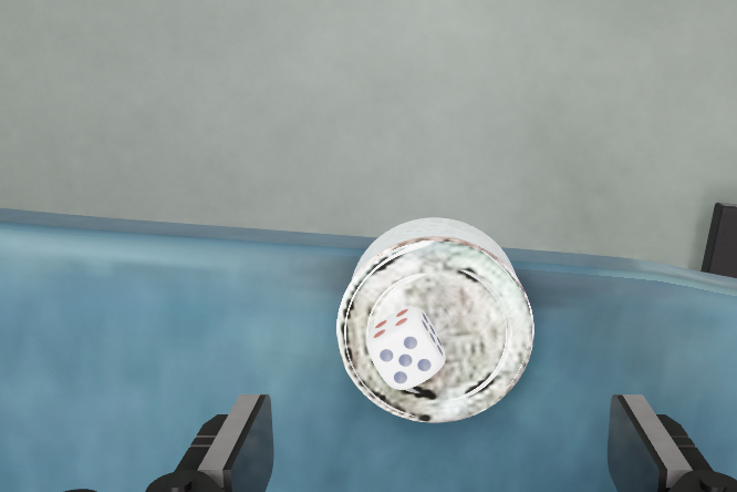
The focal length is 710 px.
Could you work out the full three-part move from my fingertips to the white die seen at [409, 340]? Measure in inches. Positive means left and up and forward.
0.3, 0.6, 0.6
how far from pixel [502, 256] are the gripper tips right now
Measure in inches.
2.4
Estimate the straight-line distance from the gripper tips to pixel [520, 424]. Measure in inches.
3.3
tcp to pixel [6, 270] along the approach axis, how far
Measure in inches.
2.6
How far across, left or right, is pixel [6, 270] from the jaws? Measure in inches. Use signs: + is left.
5.8
